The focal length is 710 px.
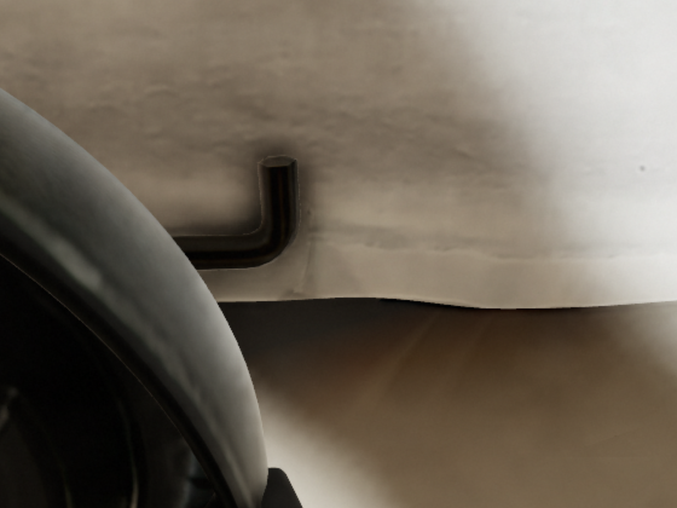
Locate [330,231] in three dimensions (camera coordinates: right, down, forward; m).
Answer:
(-0.002, -0.006, 0.182)

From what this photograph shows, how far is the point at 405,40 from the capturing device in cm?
16.4

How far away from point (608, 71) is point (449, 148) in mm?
41

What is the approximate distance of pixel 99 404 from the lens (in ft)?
0.35

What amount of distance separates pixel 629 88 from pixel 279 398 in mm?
121

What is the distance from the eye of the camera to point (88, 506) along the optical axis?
0.11 m

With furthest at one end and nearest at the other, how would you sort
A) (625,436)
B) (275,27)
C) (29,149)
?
(625,436) → (275,27) → (29,149)

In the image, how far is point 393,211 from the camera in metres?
0.18

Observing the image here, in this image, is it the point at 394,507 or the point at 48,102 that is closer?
the point at 48,102

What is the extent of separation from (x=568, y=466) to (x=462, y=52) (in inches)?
5.11

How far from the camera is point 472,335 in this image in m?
0.20

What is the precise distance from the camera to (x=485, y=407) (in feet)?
0.68

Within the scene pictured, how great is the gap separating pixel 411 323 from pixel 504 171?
4.8cm

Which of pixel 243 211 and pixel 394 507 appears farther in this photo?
pixel 394 507

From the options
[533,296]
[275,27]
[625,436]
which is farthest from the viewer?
[625,436]

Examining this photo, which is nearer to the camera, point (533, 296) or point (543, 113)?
point (543, 113)

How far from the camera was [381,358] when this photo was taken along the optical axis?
0.653 ft

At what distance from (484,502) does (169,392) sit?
0.17 metres

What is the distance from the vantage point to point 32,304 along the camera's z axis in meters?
0.10

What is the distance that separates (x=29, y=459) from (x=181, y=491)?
0.03m

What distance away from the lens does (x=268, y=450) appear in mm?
209

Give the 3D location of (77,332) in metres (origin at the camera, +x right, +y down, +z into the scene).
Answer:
(-0.038, 0.011, 0.102)

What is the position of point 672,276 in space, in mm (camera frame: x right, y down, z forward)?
(89, 6, 195)
